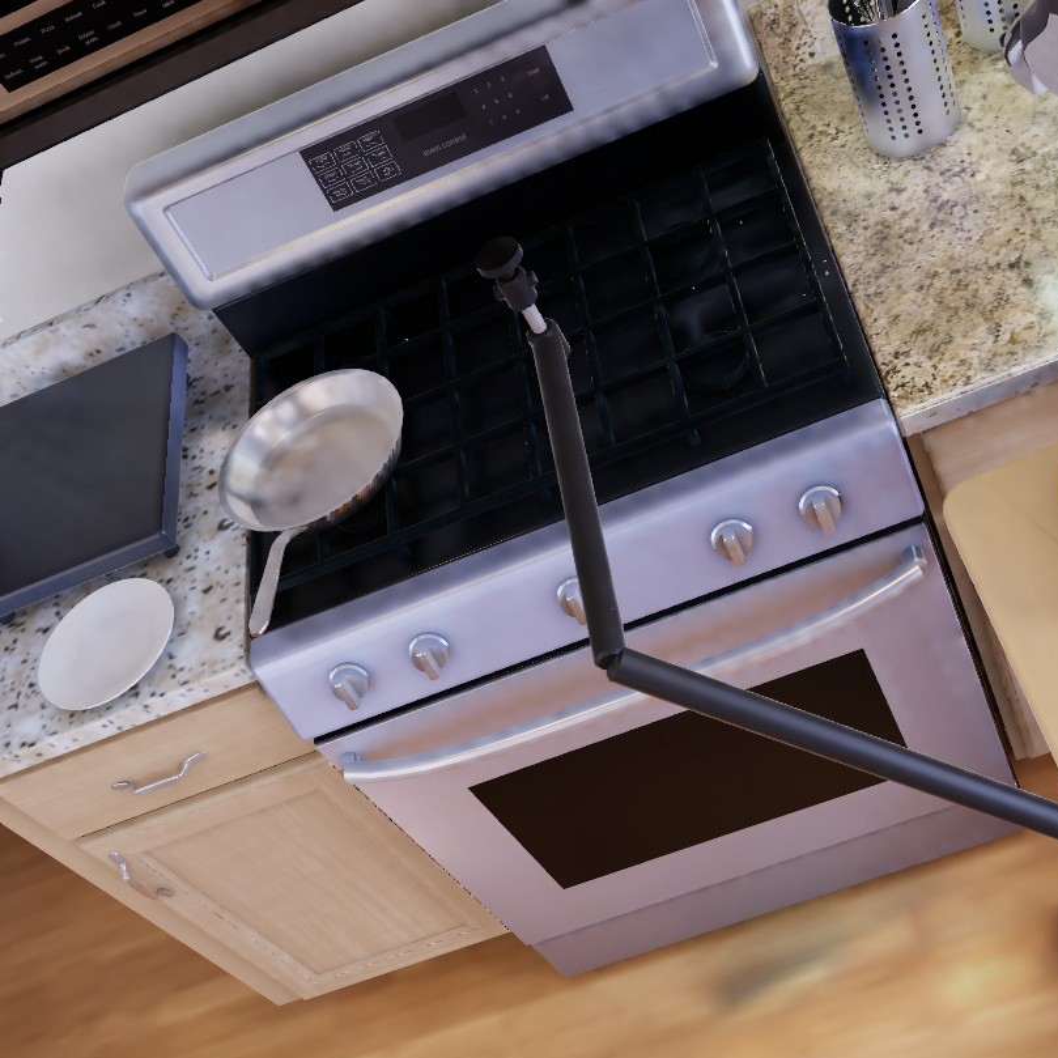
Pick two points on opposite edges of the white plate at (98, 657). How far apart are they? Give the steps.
Physical span ≈ 18.4 cm
Edge pixels: (49, 700), (162, 587)
Apparent span = sqrt((162 - 49)^2 + (700 - 587)^2) = 160 px
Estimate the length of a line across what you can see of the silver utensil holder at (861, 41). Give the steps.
Physical span ≈ 12.1 cm
Edge pixels: (850, 83), (949, 58)
Apparent span = sqrt((949 - 850)^2 + (83 - 58)^2) = 102 px
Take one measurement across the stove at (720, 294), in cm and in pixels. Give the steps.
Physical span ≈ 27.2 cm
Edge pixels: (584, 343), (812, 262)
Apparent span = sqrt((812 - 584)^2 + (343 - 262)^2) = 242 px
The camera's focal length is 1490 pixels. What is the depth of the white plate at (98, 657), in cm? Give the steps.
Depth = focal length * physical span / apparent span = 1490 * 18.4 / 160 = 171.3 cm
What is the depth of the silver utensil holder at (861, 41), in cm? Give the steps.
Depth = focal length * physical span / apparent span = 1490 * 12.1 / 102 = 176.8 cm
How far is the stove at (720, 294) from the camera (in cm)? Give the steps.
Depth = focal length * physical span / apparent span = 1490 * 27.2 / 242 = 167.5 cm
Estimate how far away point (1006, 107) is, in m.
1.735
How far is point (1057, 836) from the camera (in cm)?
115.9
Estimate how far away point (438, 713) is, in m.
1.730
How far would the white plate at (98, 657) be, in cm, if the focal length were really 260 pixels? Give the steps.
Depth = focal length * physical span / apparent span = 260 * 18.4 / 160 = 29.9 cm
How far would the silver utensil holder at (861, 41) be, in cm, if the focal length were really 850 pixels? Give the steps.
Depth = focal length * physical span / apparent span = 850 * 12.1 / 102 = 100.8 cm
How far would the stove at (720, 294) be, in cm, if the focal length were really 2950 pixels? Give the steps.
Depth = focal length * physical span / apparent span = 2950 * 27.2 / 242 = 331.6 cm
